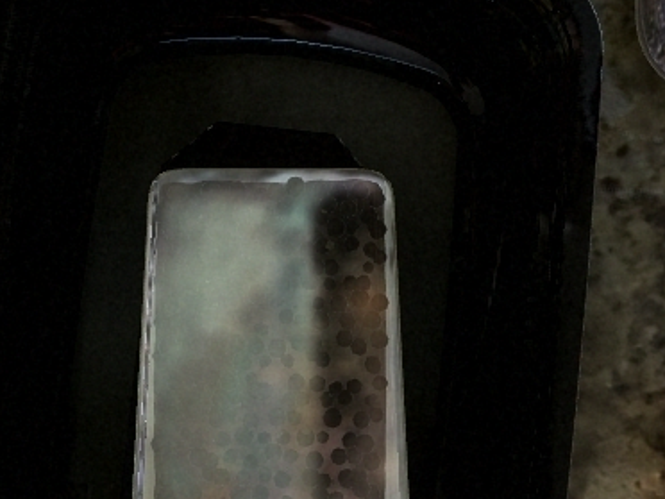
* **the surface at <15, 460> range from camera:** 20 centimeters
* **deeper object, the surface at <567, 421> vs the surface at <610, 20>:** The surface at <610, 20>
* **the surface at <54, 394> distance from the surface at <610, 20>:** 19 centimeters
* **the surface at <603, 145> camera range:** 24 centimeters
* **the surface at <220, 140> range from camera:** 23 centimeters
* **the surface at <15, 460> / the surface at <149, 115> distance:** 10 centimeters
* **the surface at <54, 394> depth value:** 22 centimeters
